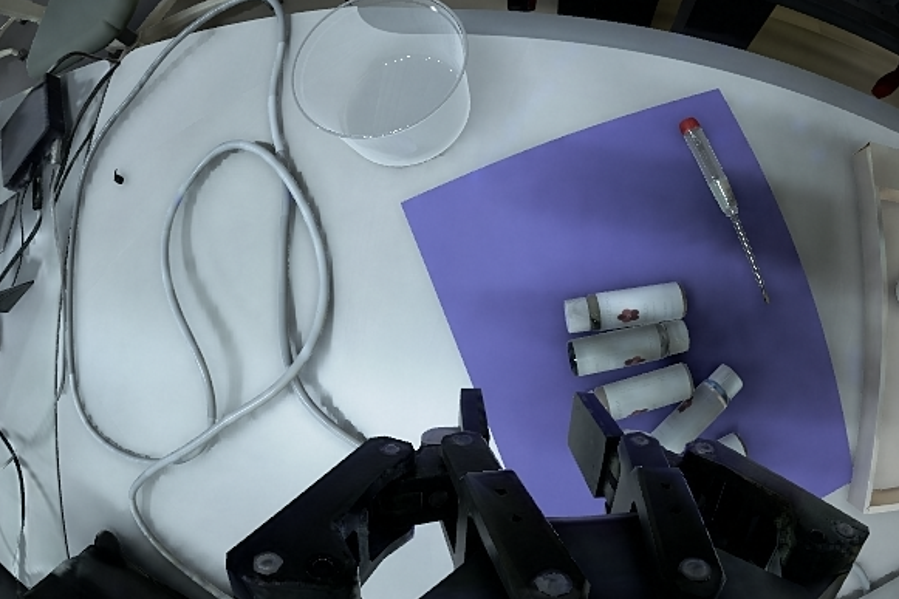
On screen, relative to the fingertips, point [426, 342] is higher.
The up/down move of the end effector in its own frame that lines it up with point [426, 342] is 2.0 cm down.
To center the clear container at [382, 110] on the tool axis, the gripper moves 7.5 cm to the left and 14.8 cm up.
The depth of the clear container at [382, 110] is 32.7 cm.
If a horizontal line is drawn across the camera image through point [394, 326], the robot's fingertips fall below it.
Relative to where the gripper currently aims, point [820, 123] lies 27.1 cm to the right and 16.4 cm up.
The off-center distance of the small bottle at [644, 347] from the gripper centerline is 9.4 cm to the right.
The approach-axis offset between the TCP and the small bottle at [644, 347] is 10.7 cm.
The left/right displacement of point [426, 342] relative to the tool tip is 4.1 cm to the left.
